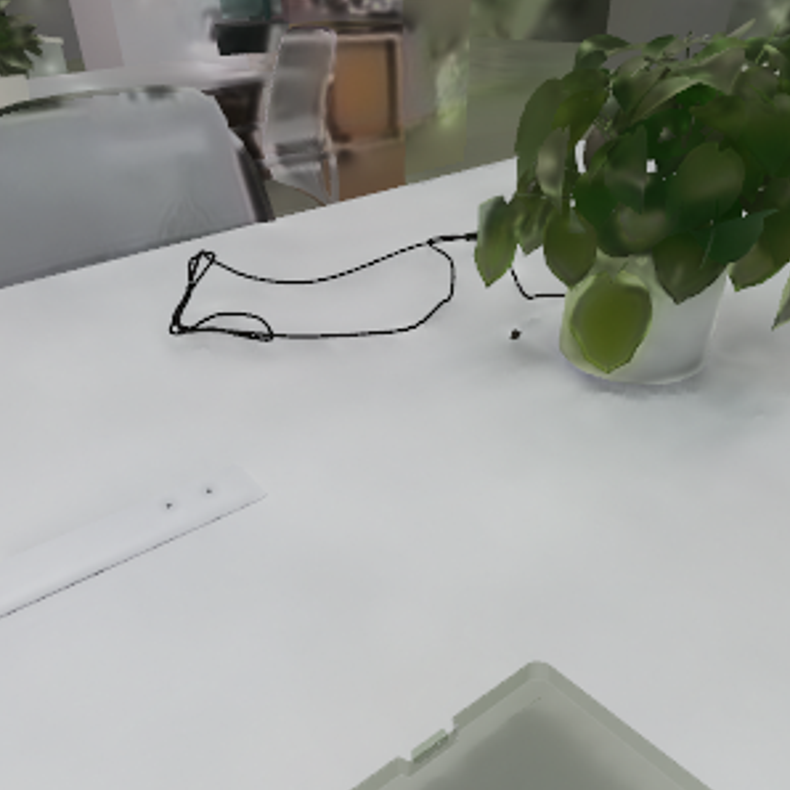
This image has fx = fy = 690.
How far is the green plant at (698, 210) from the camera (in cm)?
60.2
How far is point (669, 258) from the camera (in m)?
0.562
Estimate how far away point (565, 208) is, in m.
0.598
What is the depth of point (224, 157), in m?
1.116
